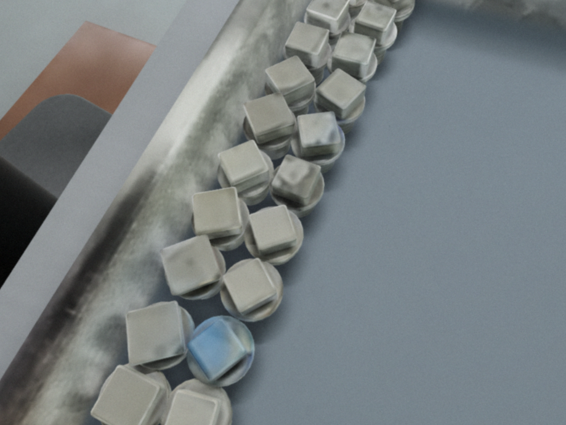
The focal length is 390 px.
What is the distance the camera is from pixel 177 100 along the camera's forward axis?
17.4cm

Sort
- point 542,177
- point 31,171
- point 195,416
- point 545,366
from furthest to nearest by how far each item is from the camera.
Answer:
point 31,171
point 542,177
point 545,366
point 195,416

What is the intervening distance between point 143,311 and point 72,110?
0.643 meters

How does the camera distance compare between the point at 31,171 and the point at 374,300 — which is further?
the point at 31,171

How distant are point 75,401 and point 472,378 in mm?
159

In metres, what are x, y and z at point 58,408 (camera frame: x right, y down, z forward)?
(-0.081, 0.070, 0.143)

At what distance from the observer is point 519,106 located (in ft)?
0.704

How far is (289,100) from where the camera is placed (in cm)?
19.8

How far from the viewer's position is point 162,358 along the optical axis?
14.8cm

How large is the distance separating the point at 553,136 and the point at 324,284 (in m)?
0.146

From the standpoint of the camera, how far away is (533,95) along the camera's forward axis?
0.711 ft

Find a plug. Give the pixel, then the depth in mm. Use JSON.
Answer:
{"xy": [199, 259], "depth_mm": 162}

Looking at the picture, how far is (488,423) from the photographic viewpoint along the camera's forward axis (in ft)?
0.514

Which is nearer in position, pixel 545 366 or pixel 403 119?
pixel 545 366

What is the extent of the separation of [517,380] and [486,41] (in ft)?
0.609

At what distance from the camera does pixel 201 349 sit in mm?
147

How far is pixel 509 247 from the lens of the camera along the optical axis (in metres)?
0.184

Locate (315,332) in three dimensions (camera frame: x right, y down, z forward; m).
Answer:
(0.015, 0.054, 0.175)
